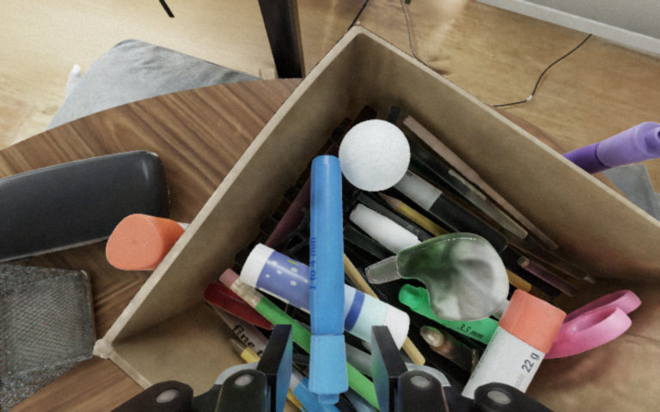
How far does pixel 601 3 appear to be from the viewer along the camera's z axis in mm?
1225

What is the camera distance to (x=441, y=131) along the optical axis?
0.187 m

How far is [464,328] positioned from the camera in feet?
0.615

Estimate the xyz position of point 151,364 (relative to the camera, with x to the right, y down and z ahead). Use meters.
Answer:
(-0.084, 0.075, 0.140)

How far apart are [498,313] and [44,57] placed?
73.82 inches

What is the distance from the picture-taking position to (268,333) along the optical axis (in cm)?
20.4

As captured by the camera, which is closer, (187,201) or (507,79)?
(187,201)

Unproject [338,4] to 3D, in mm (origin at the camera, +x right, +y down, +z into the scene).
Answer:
(37, -921, 1359)

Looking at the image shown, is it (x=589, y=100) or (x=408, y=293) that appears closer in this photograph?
(x=408, y=293)

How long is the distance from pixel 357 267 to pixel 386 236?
37 millimetres

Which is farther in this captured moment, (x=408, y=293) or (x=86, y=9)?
(x=86, y=9)

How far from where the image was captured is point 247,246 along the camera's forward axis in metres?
0.226

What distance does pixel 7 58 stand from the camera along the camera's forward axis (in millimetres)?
1282

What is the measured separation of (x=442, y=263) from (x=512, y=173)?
2.72 inches

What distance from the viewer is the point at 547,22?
1.358 m

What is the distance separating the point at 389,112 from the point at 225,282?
14.0cm

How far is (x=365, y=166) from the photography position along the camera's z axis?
162mm
